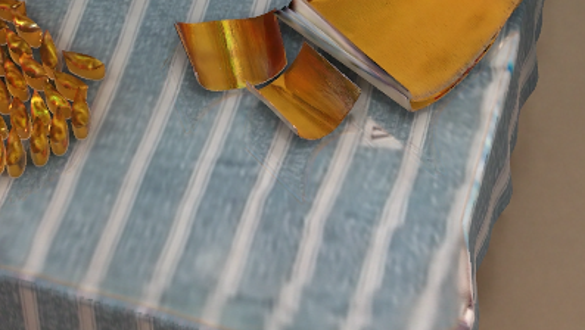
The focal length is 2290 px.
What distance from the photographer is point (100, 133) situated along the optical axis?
2763 millimetres

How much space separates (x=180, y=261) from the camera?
2643 millimetres

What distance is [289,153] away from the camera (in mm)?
2735

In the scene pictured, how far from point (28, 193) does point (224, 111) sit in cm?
26.0

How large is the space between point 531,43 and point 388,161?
0.33 m

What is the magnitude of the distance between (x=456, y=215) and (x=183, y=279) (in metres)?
0.33

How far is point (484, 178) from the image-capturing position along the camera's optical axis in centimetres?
273.2

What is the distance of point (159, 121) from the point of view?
2.77m

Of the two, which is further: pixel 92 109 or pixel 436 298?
pixel 92 109

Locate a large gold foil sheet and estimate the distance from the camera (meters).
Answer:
(445, 16), 2.847 meters

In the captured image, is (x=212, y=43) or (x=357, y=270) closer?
(x=357, y=270)

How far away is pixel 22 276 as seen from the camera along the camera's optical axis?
8.657 ft

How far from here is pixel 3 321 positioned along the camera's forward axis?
8.917 ft

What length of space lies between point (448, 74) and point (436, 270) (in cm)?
28.5

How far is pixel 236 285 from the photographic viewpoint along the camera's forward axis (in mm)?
2620

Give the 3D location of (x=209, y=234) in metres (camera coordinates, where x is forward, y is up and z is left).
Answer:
(2.667, -0.082, 0.096)

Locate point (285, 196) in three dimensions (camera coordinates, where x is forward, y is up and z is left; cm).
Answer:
(269.7, -3.7, 0.9)
